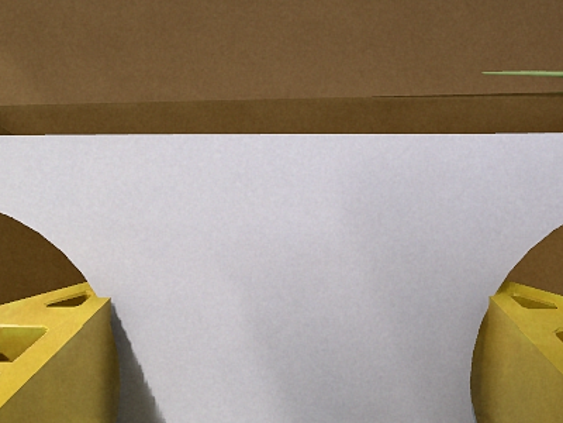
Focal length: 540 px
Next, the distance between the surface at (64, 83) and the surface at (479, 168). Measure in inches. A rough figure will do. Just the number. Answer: 6
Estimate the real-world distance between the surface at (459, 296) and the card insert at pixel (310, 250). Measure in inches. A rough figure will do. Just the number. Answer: 1
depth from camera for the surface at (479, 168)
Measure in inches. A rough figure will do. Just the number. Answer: 3
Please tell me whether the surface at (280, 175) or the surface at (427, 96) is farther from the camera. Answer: surface at (427, 96)
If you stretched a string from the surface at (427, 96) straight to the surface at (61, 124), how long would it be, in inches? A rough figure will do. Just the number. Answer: 5
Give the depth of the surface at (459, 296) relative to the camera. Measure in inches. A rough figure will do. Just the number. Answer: 3
